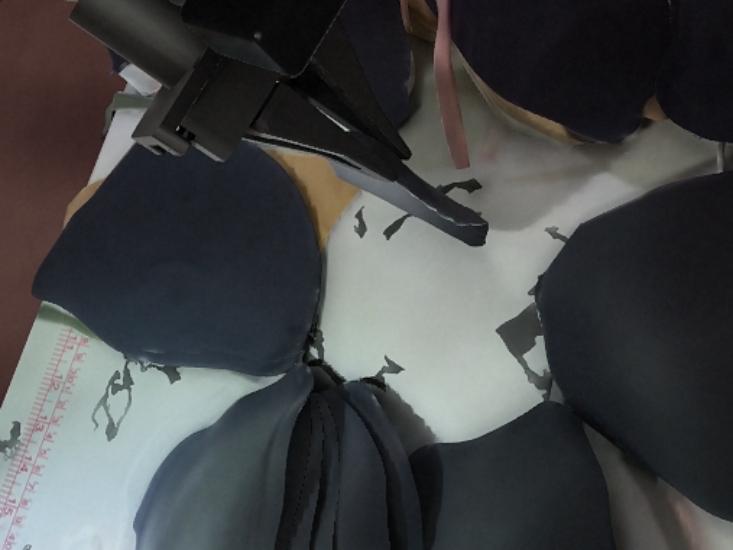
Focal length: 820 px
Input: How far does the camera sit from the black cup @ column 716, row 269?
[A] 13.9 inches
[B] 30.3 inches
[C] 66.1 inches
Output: [A] 13.9 inches
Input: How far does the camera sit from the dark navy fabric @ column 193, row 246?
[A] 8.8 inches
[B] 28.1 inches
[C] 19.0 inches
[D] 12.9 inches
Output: [C] 19.0 inches
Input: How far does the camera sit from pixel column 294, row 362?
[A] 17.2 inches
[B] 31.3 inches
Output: [A] 17.2 inches
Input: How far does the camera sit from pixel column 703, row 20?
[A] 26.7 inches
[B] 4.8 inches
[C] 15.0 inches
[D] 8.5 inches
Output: [C] 15.0 inches
